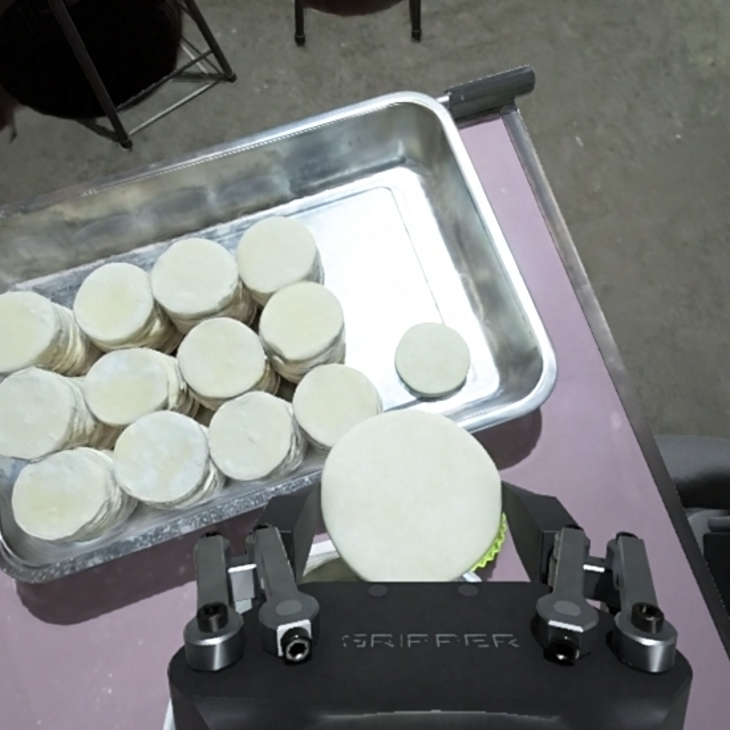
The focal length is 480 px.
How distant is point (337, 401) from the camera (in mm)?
404

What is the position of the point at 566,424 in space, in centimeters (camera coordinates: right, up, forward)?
(19.2, -5.8, 44.3)

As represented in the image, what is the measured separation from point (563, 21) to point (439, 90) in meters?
0.485

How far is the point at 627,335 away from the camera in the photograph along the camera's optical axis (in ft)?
4.193

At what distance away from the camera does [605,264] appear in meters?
1.347

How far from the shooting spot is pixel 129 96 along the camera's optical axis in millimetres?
1536

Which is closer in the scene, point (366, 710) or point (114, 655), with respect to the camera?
point (366, 710)

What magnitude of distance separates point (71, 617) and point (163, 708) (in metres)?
0.113

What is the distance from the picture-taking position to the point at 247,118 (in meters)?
1.509

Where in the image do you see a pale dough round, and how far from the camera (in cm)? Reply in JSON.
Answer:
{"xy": [447, 490], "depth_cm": 18.6}

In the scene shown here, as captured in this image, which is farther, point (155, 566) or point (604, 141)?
point (604, 141)

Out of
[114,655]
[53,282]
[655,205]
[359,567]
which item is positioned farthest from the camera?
[655,205]

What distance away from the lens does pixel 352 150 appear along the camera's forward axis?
0.519 m

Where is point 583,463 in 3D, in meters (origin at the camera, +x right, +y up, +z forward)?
(0.204, -0.094, 0.429)

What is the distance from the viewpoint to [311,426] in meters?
0.397

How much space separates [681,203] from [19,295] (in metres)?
1.604

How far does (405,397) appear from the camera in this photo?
0.458m

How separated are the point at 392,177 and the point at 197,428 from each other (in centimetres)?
33.0
